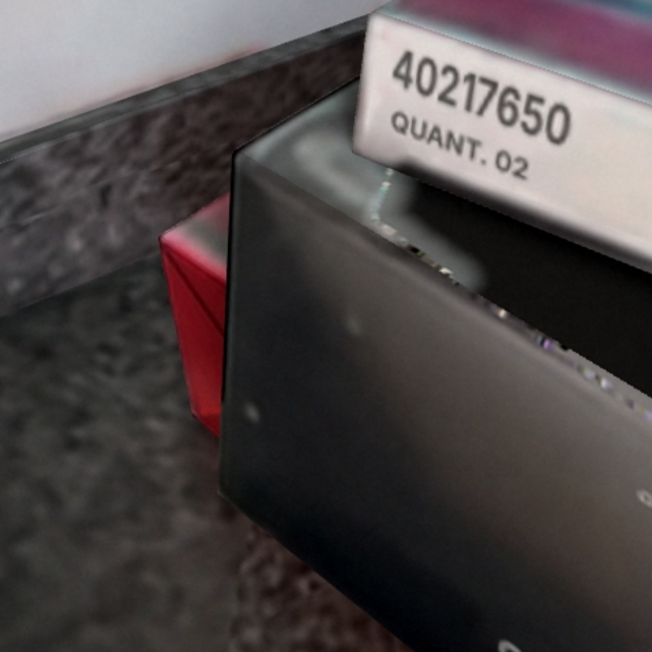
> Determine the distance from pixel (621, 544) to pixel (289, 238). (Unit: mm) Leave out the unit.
63
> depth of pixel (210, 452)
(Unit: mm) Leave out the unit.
252
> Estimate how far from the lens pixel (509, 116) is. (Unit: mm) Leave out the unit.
138
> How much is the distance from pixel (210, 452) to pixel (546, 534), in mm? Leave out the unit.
132
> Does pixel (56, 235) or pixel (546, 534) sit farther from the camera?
pixel (56, 235)
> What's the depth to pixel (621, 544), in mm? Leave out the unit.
126
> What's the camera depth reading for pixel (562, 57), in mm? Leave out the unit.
136
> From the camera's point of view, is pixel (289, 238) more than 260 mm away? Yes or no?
No
